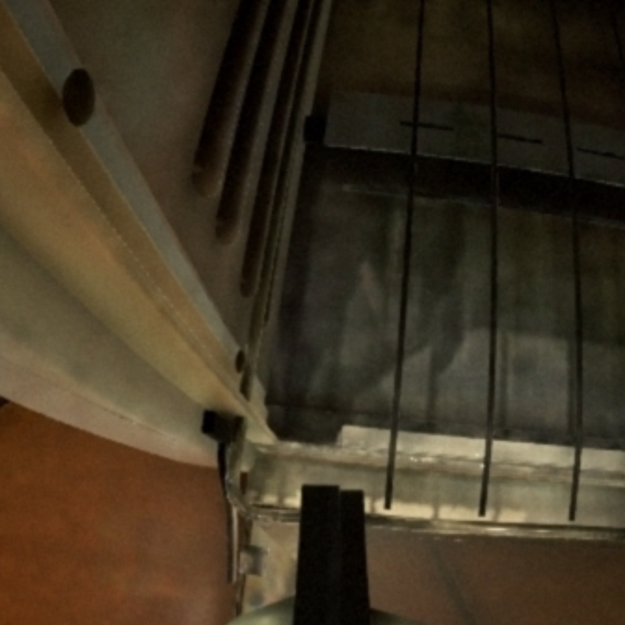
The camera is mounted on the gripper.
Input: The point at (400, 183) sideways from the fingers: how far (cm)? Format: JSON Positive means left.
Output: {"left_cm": -2.0}
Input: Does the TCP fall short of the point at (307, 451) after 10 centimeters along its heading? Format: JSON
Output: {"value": false}
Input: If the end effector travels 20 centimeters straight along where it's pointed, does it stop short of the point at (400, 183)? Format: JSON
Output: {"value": false}
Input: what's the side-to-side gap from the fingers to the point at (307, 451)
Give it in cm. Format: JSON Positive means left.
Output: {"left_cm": 0.8}
